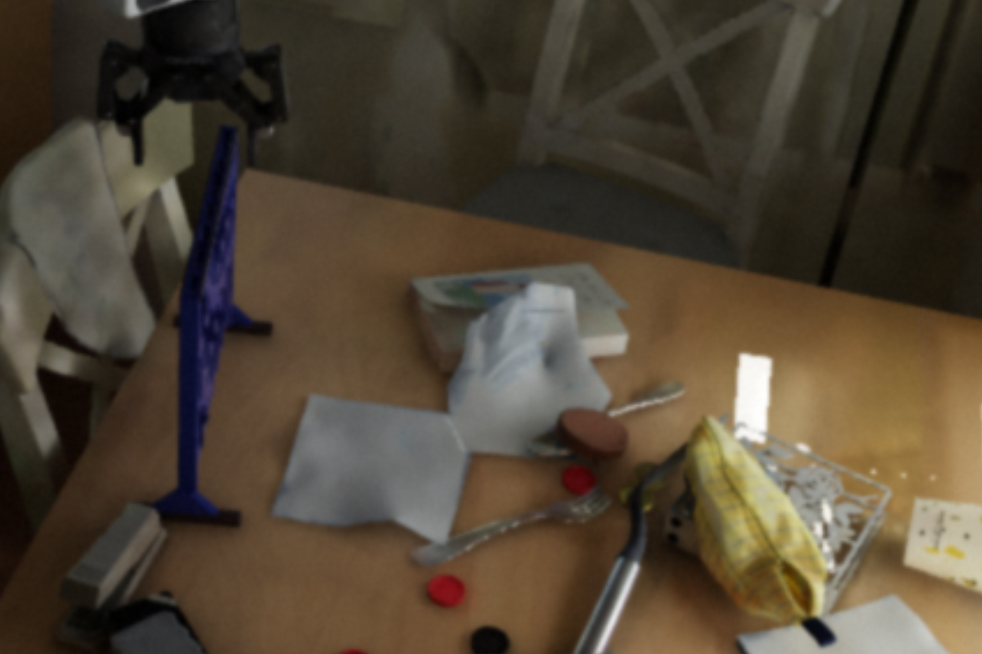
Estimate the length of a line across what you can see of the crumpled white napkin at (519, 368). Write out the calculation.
True size ≈ 13.8 cm
Edge pixels: (460, 363), (598, 375)
Size in the image = √((598 - 460)² + (375 - 363)²) = 139 px
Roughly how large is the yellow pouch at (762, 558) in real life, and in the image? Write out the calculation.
True size ≈ 20.1 cm
Edge pixels: (688, 439), (813, 639)
Size in the image = √((813 - 688)² + (639 - 439)²) = 236 px
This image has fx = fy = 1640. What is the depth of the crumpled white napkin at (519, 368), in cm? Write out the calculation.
Distance = focal length × true size / size in the image = 1640 × 13.8 / 139 = 162.8 cm
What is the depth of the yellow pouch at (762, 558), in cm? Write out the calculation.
Distance = focal length × true size / size in the image = 1640 × 20.1 / 236 = 139.7 cm
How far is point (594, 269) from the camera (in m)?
1.79
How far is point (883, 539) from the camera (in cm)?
149.3
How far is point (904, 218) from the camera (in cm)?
249.0
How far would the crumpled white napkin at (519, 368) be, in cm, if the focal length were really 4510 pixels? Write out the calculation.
Distance = focal length × true size / size in the image = 4510 × 13.8 / 139 = 447.8 cm
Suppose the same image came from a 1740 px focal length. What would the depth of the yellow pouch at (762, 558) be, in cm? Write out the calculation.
Distance = focal length × true size / size in the image = 1740 × 20.1 / 236 = 148.2 cm
